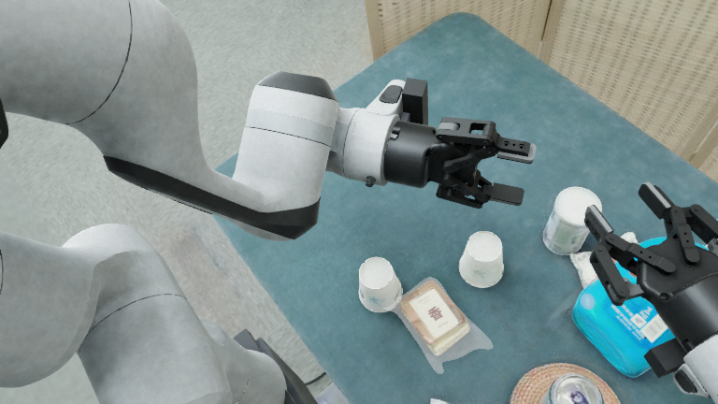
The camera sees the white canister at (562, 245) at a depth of 88 centimetres.
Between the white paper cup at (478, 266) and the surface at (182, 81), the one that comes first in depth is the surface at (182, 81).
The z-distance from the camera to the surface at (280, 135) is 56 centimetres.
